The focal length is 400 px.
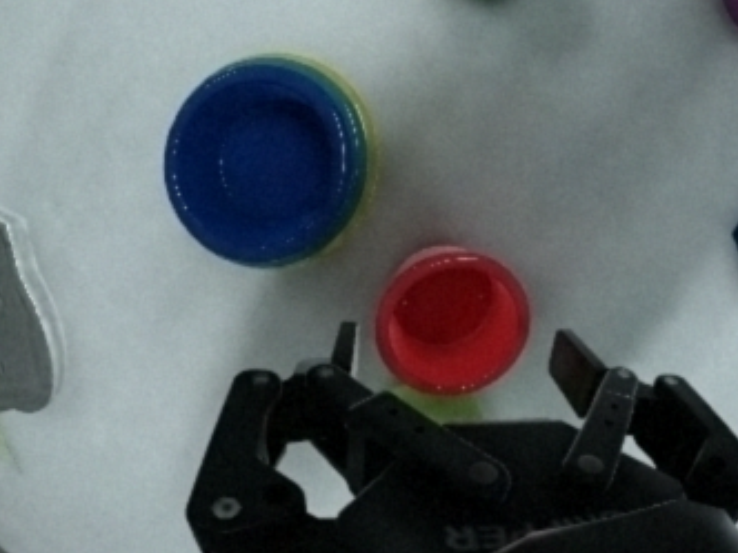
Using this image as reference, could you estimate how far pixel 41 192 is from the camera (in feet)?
0.641

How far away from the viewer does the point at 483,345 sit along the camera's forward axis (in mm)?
194

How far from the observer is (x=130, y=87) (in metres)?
0.177

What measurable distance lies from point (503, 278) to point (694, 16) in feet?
0.702

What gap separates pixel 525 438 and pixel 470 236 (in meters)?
0.126

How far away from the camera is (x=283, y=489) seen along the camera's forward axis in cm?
7.1

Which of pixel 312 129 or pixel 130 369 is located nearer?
pixel 312 129

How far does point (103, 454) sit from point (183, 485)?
77mm

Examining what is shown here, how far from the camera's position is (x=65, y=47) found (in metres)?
0.167

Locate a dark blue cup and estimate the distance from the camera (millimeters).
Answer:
[287,152], 172 millimeters

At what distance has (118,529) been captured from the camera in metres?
0.298

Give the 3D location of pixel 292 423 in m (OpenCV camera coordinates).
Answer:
(-0.022, 0.042, 0.109)

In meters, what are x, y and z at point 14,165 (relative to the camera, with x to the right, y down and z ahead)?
(-0.241, -0.076, 0.190)

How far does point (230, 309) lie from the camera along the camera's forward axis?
215mm

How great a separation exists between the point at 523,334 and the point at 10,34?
1.218 ft

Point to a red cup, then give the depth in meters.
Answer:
[496, 338], 0.187 meters

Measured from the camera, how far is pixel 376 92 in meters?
0.178

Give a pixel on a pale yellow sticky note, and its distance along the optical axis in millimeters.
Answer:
(1, 449), 276 millimeters

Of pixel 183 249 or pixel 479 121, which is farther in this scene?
pixel 183 249

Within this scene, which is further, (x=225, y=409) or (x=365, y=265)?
(x=365, y=265)
